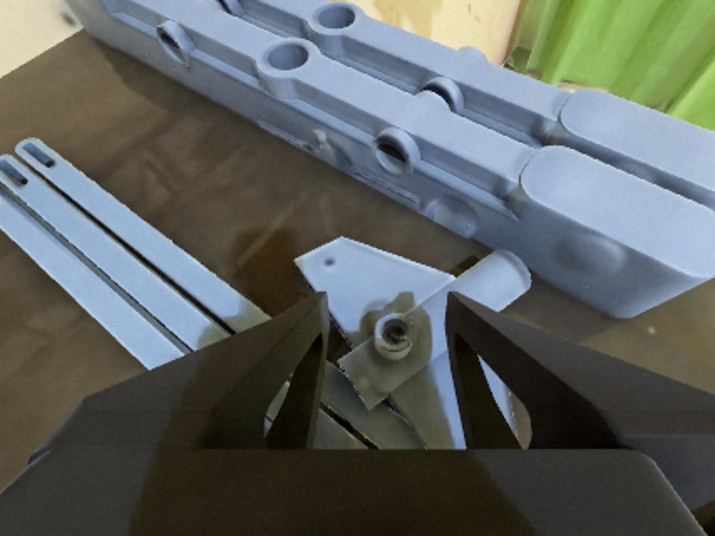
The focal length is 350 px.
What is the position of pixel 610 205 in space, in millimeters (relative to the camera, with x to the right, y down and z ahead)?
(101, -25, 133)

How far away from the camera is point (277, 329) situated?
0.075 meters

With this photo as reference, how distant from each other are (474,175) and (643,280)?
0.080 metres

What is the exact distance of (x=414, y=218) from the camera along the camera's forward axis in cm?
19.3

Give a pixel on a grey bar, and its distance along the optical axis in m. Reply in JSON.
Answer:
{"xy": [203, 288], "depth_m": 0.165}

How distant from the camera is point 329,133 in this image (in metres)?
0.188

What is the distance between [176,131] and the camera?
23.4cm

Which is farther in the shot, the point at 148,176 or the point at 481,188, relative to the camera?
the point at 148,176

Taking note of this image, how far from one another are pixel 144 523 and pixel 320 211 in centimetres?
17.3

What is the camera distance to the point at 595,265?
5.59 inches

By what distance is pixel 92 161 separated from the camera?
22.6cm

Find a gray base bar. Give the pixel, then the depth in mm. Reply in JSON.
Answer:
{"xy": [555, 226], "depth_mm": 140}

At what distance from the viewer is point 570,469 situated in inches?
1.38

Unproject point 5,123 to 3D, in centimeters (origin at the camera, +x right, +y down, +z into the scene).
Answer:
(-23.2, -9.6, 24.6)

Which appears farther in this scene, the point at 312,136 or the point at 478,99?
the point at 312,136

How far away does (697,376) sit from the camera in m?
0.147

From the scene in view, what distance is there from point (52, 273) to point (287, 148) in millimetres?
135

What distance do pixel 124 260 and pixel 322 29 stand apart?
0.529 feet
